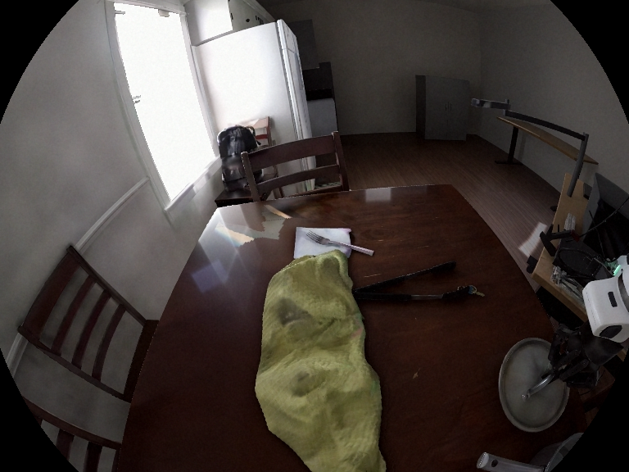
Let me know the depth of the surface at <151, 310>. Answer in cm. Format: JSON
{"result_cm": 100.7}
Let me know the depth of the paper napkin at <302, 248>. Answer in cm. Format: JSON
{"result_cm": 64.2}
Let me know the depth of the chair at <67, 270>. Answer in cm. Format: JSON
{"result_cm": 50.1}
